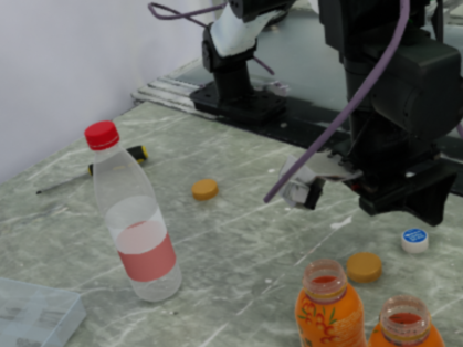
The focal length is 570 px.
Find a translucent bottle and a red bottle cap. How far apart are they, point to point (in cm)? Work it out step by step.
Translucent bottle: at (138, 221), depth ≈ 62.7 cm
Red bottle cap: at (98, 133), depth ≈ 57.9 cm
Offset in the image plane ≈ 9.4 cm
Depth offset = 62.7 - 57.9 = 4.8 cm
Distance = sqrt(offset in the image plane^2 + depth offset^2) = sqrt(9.4^2 + 4.8^2) = 10.6 cm
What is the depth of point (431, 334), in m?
0.467
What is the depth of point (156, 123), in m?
1.105
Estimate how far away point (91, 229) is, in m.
0.865
